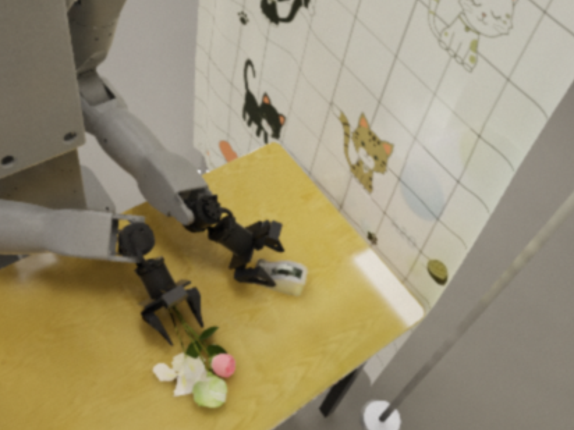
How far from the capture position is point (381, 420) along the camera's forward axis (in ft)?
6.74

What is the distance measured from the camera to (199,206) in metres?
1.29

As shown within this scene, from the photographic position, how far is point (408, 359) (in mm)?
2222

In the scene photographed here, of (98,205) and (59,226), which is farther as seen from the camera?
(98,205)

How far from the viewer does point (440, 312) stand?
2346 millimetres

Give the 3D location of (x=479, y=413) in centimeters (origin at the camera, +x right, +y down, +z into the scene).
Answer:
(63.2, 65.3, 215.0)

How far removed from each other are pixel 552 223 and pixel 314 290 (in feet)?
1.76

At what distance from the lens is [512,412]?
7.121 feet

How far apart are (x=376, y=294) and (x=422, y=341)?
86.5cm

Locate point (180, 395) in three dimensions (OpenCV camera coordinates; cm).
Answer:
(-21.0, 35.7, 128.8)

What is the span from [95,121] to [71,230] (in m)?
0.30

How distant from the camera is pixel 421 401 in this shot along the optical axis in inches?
84.41

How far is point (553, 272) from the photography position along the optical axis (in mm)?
2524

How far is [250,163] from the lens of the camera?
1.65 meters

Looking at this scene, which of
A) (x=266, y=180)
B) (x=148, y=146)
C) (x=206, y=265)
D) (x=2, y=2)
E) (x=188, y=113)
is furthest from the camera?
(x=188, y=113)

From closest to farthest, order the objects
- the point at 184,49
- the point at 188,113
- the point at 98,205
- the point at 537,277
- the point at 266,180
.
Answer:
1. the point at 266,180
2. the point at 98,205
3. the point at 537,277
4. the point at 188,113
5. the point at 184,49

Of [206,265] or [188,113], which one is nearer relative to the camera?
[206,265]

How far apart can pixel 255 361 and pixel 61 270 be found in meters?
0.46

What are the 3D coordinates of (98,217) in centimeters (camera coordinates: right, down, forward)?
(-35.8, 0.5, 124.6)

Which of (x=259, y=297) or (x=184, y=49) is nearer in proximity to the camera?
(x=259, y=297)

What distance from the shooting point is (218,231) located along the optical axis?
1.36 meters

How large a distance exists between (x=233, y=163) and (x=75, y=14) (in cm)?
54.8

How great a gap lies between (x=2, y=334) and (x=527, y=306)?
6.004 feet
